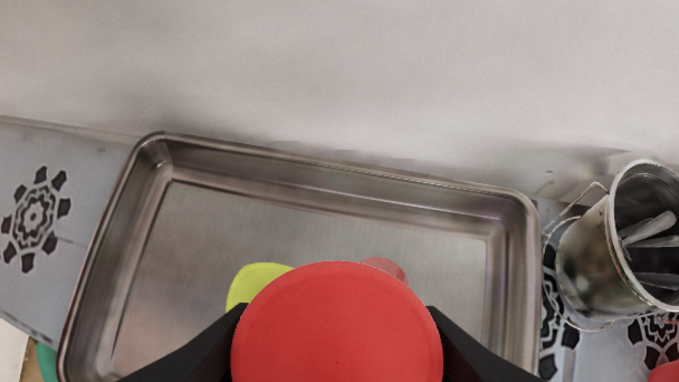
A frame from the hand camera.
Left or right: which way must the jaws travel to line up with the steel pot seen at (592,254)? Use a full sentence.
Compared with the jaws, the steel pot seen at (592,254) is off to the right.
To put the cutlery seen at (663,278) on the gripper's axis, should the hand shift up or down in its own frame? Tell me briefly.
The gripper should go down.
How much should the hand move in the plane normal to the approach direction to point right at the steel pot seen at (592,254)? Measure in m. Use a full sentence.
The gripper should go 0.243 meters to the right and 0.106 meters down.
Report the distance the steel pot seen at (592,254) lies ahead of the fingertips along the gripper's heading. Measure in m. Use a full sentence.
Ignoring sideways offset, the steel pot seen at (592,254) is ahead of the fingertips along the gripper's axis by 0.164 meters.
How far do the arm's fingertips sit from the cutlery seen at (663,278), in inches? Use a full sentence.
Distance from the claw tips to the cutlery seen at (663,278) is estimated at 15.3 inches.
